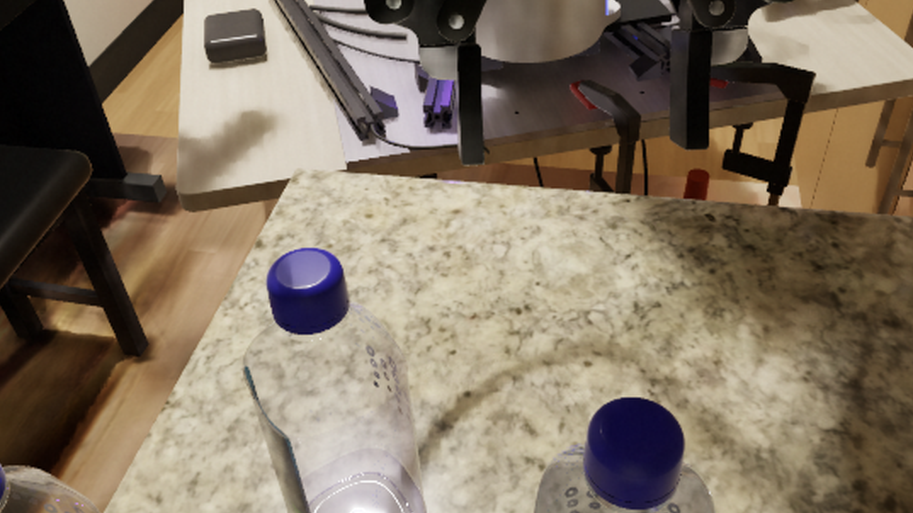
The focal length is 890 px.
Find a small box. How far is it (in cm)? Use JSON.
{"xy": [247, 34], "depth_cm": 91.8}
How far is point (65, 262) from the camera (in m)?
1.934
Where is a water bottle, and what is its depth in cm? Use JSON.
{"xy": [368, 496], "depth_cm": 39.4}
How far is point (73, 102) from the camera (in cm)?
193.3
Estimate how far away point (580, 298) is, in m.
0.572
